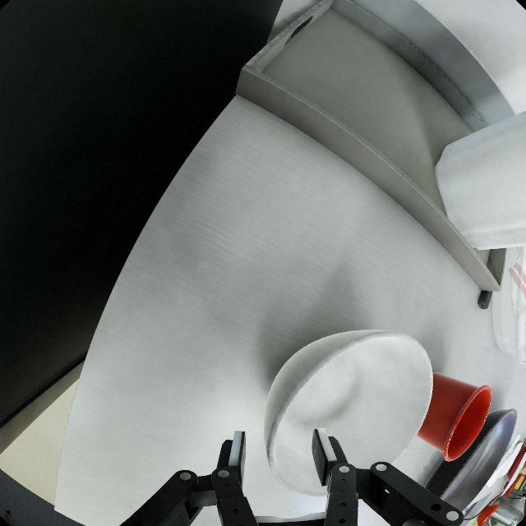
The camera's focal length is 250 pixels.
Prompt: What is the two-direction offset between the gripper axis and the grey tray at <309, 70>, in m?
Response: right: 0.038 and up: 0.321

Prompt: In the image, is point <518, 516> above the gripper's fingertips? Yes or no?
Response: No

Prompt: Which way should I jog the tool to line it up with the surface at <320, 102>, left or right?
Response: right

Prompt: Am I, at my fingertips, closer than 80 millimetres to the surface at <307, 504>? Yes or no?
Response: No

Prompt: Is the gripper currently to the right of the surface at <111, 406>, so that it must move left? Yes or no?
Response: Yes

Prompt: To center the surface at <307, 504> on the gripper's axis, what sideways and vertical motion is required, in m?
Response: right: 0.042 and down: 0.167

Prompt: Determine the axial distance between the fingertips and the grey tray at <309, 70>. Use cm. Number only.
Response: 5.3

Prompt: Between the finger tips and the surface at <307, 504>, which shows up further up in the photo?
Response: The finger tips

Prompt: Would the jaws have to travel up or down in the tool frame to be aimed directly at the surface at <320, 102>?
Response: up

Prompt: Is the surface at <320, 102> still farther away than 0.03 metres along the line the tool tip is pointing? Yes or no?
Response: Yes

